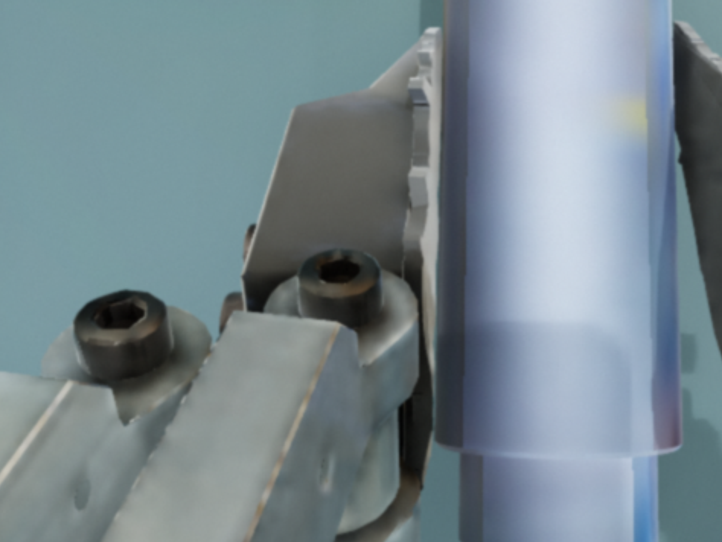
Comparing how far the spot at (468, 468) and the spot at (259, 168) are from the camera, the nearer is the spot at (468, 468).
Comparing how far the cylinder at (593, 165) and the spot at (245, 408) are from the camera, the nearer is the spot at (245, 408).
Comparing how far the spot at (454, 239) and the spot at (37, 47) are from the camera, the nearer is the spot at (454, 239).
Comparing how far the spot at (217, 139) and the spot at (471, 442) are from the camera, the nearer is the spot at (471, 442).
